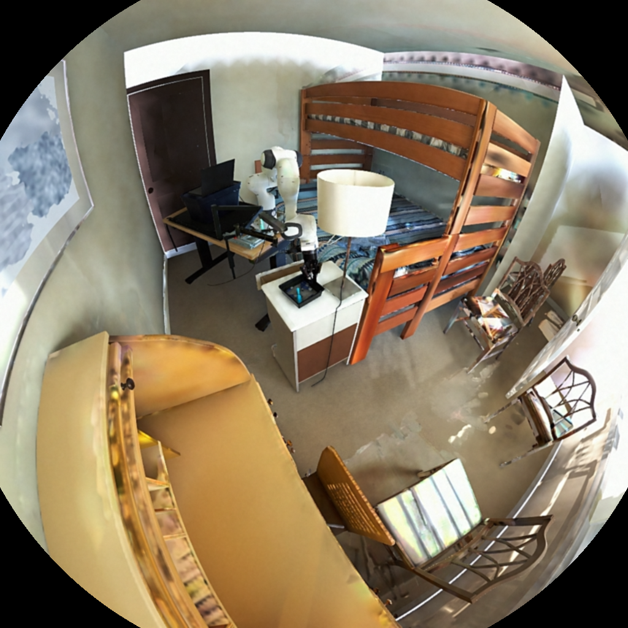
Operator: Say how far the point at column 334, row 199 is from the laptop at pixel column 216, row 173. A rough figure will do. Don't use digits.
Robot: One hundred twenty-four centimetres.
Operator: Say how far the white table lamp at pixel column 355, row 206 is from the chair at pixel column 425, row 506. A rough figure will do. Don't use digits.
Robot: One hundred twenty-seven centimetres.
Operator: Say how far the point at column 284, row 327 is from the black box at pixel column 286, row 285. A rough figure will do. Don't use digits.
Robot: Twenty-one centimetres.
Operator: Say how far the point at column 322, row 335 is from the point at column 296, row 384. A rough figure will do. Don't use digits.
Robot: Forty-four centimetres.
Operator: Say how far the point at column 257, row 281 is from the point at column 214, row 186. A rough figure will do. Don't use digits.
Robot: Eighty-eight centimetres.
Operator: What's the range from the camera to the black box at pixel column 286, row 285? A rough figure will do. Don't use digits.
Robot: One hundred twenty-six centimetres.
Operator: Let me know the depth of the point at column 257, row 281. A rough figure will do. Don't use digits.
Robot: One hundred fifty-one centimetres.
